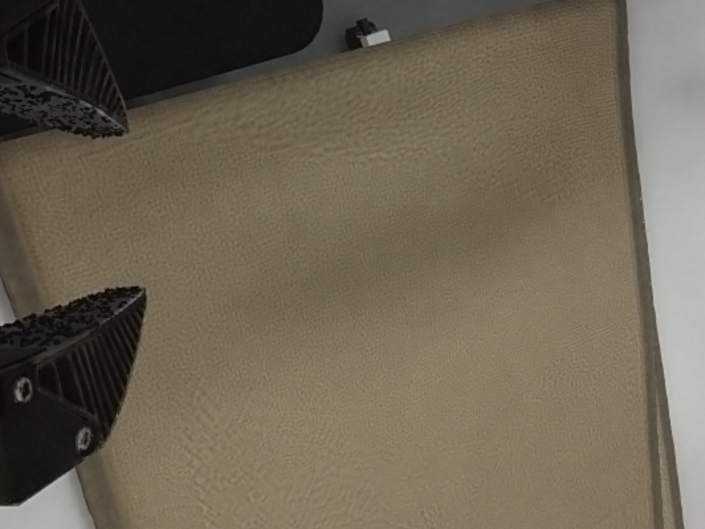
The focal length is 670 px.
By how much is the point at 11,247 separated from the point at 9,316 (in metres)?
0.03

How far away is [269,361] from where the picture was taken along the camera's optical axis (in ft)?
1.00

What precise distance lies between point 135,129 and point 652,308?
1.077ft

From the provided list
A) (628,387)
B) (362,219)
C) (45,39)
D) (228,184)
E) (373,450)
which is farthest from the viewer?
(628,387)

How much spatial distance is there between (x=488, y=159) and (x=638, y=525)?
0.28 m

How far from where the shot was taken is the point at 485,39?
1.074 feet

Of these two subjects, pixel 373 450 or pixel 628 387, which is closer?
pixel 373 450

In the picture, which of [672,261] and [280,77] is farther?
[672,261]

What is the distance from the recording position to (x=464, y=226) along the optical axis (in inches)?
13.51

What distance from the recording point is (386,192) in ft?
1.05

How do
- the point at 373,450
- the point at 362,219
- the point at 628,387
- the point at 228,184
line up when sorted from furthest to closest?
1. the point at 628,387
2. the point at 373,450
3. the point at 362,219
4. the point at 228,184

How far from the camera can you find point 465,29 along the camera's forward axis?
0.32 m

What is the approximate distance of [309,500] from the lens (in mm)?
326

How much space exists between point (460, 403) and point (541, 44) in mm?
193

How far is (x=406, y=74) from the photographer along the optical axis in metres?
0.31

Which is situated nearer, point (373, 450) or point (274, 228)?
point (274, 228)

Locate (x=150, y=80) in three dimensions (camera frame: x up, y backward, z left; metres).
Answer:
(0.193, -0.713, 0.212)

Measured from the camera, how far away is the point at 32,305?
0.838ft

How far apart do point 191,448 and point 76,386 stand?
0.515ft

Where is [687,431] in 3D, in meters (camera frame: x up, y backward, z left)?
(-0.117, -0.465, -0.234)

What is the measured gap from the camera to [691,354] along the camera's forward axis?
0.45 metres

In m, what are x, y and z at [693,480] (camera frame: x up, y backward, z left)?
(-0.155, -0.478, -0.245)

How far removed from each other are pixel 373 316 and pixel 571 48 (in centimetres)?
17.9
